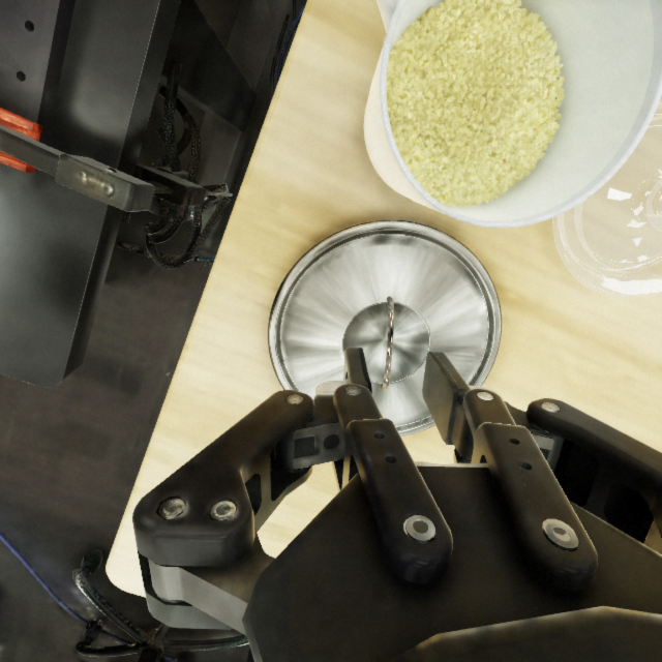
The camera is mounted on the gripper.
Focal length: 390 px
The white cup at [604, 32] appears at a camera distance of 11 centimetres.
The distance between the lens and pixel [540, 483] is 8 centimetres.
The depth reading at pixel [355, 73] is 17 centimetres.
